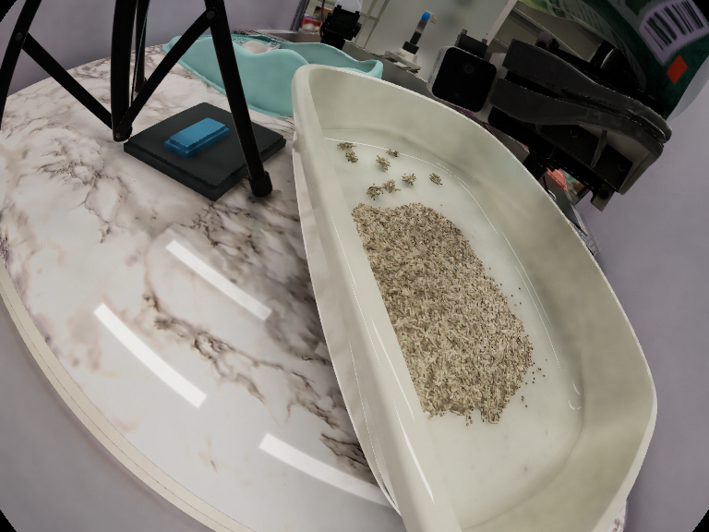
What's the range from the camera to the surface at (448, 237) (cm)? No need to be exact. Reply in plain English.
The surface at (448, 237) lies at roughly 31 cm from the camera.
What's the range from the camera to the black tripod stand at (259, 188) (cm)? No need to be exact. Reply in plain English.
The black tripod stand at (259, 188) lies at roughly 24 cm from the camera.
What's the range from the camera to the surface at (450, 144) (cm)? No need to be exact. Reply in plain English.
The surface at (450, 144) lies at roughly 41 cm from the camera.
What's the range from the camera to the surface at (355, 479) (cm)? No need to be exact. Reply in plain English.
The surface at (355, 479) lies at roughly 14 cm from the camera.
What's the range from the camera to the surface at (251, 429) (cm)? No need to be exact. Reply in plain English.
The surface at (251, 429) lies at roughly 14 cm from the camera.
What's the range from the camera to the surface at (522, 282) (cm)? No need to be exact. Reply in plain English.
The surface at (522, 282) lies at roughly 33 cm from the camera.
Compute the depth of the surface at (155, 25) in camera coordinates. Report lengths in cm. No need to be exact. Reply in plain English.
The range from the camera to the surface at (155, 25) is 40 cm.
